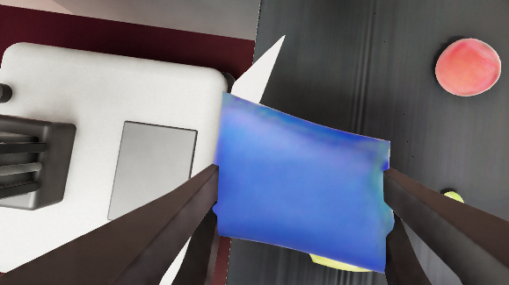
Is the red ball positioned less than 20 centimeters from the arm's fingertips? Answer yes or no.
yes
